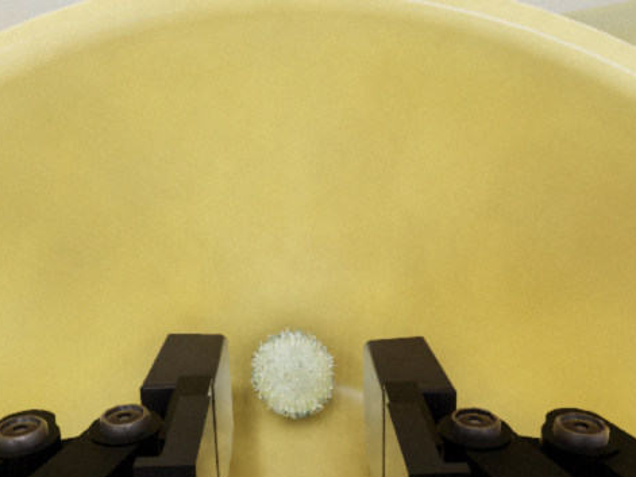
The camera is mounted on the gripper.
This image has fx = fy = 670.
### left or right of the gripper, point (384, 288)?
For point (384, 288), it's right.

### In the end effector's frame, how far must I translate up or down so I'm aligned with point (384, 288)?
It's 10 mm up.

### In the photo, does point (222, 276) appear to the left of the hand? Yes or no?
yes

